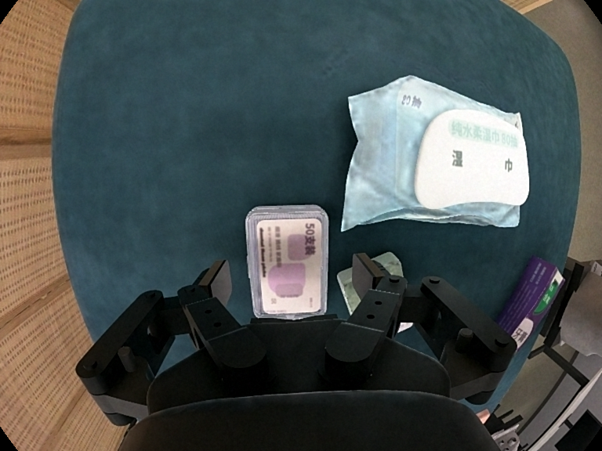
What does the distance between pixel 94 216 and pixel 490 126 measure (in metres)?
0.336

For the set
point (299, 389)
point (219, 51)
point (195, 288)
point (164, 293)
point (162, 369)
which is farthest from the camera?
point (162, 369)

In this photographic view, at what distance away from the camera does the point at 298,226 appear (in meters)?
0.167

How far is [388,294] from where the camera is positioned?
0.083m

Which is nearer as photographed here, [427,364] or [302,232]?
[427,364]

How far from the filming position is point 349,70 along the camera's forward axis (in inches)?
6.58

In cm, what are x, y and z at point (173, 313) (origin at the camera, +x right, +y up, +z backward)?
(-5.5, -3.8, -9.4)

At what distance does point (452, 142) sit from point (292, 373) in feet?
0.503

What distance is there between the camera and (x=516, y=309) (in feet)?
0.712

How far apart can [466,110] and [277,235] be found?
0.156 meters

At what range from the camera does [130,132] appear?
165mm

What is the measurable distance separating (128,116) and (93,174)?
0.064m

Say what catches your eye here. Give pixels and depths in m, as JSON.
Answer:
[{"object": "purple toothpaste box", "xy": [532, 286], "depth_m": 0.207}, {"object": "light blue wet wipes pack", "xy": [416, 174], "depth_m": 0.136}, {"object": "clear floss pick box", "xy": [272, 250], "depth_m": 0.170}]

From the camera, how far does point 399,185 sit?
0.483ft

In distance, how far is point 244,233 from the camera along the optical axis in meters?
0.192

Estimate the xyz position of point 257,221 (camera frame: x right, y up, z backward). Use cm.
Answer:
(-3.0, 0.3, -17.0)

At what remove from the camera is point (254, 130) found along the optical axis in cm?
17.4

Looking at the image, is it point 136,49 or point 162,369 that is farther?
point 162,369
